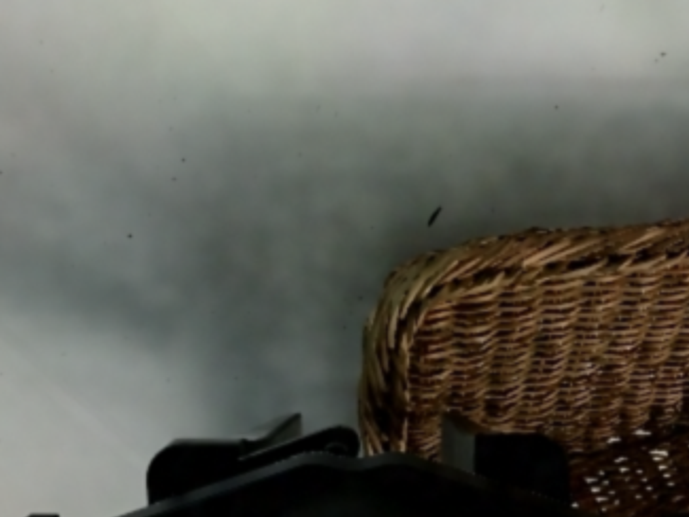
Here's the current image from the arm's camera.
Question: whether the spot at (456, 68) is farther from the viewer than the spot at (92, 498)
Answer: No.

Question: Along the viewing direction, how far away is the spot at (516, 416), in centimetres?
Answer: That's 25.9 centimetres.

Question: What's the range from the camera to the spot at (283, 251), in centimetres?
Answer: Roughly 21.5 centimetres.

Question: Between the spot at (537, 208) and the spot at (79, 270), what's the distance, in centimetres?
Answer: Best guess: 20.3 centimetres.

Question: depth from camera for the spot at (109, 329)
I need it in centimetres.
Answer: Maybe 21.6 centimetres.

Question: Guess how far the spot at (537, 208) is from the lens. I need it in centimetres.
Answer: Roughly 22.8 centimetres from the viewpoint.

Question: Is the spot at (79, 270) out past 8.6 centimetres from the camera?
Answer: Yes.

